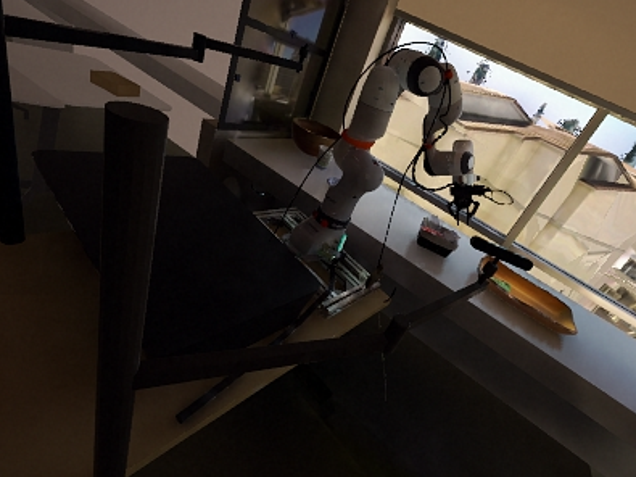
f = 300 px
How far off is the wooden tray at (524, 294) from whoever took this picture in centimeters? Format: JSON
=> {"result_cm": 122.7}
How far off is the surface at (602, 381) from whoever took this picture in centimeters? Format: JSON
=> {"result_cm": 91.0}
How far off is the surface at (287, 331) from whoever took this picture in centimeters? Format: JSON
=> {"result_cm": 84.2}
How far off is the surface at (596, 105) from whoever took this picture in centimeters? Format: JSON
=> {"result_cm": 115.7}
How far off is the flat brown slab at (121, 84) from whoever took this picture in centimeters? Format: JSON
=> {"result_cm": 167.5}
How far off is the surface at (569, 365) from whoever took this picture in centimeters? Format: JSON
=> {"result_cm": 93.2}
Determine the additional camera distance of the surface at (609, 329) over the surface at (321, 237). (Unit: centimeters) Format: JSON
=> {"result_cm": 17.4}
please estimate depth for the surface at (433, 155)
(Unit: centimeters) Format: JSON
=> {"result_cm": 106.0}
